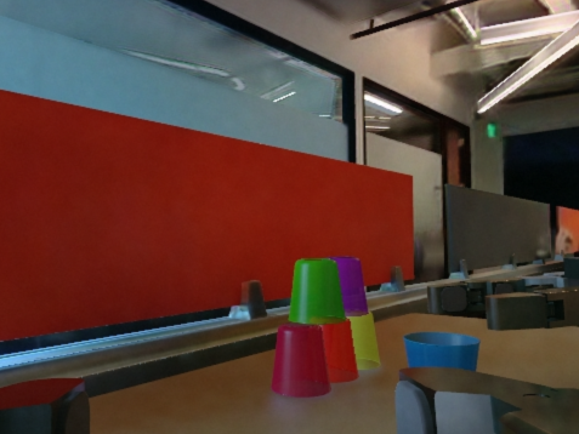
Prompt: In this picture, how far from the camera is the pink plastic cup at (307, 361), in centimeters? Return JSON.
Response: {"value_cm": 62.6}

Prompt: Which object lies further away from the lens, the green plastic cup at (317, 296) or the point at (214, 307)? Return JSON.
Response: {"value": "point at (214, 307)"}

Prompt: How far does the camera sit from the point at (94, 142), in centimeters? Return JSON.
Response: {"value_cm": 68.6}

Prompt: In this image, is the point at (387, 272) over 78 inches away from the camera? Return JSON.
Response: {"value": false}

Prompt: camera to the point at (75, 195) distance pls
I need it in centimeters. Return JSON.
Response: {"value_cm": 65.9}

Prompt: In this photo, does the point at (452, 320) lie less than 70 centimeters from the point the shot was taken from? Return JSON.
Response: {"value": false}

